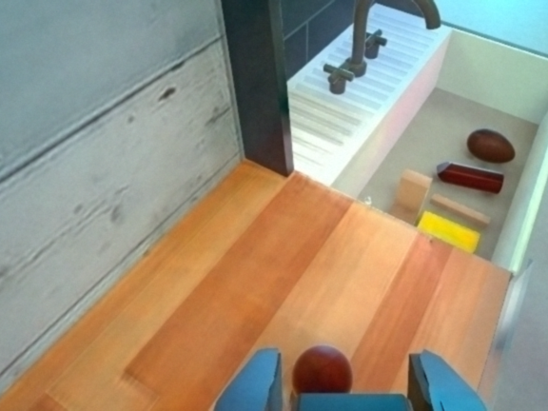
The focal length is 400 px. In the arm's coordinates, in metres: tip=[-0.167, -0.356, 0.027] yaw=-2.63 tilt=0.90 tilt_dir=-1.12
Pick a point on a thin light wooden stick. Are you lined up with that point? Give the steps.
Thin light wooden stick: at (479, 220)
Going straight down, the gripper lands at: (340, 388)
Gap right in the picture ≈ 0.170 m
Gap up in the picture ≈ 0.217 m
Picture right, in the arm's axes = (cos(yaw), sin(yaw)) = (cos(-2.63), sin(-2.63)) = (-0.872, -0.490)
Picture up, in the arm's axes = (-sin(yaw), cos(yaw)) = (0.490, -0.872)
Move = gap right · picture right + gap up · picture up = 0.170 · (-0.872, -0.490) + 0.217 · (0.490, -0.872) = (-0.042, -0.273) m
Target = tip + move = (-0.167, -0.356) + (-0.042, -0.273) = (-0.209, -0.629) m
Length of the move = √((-0.042)² + (-0.273)²) = 0.276 m
Lined up (within 0.02 m)? 0.276 ≥ 0.02, so no
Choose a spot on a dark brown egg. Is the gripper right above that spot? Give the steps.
Dark brown egg: at (489, 150)
Going straight down, the gripper lands at: (340, 388)
Gap right in the picture ≈ 0.197 m
Gap up in the picture ≈ 0.308 m
Picture right, in the arm's axes = (cos(yaw), sin(yaw)) = (cos(-2.63), sin(-2.63)) = (-0.872, -0.490)
Picture up, in the arm's axes = (-sin(yaw), cos(yaw)) = (0.490, -0.872)
Move = gap right · picture right + gap up · picture up = 0.197 · (-0.872, -0.490) + 0.308 · (0.490, -0.872) = (-0.021, -0.365) m
Target = tip + move = (-0.167, -0.356) + (-0.021, -0.365) = (-0.188, -0.721) m
Length of the move = √((-0.021)² + (-0.365)²) = 0.366 m
Lined up (within 0.02 m)? 0.366 ≥ 0.02, so no
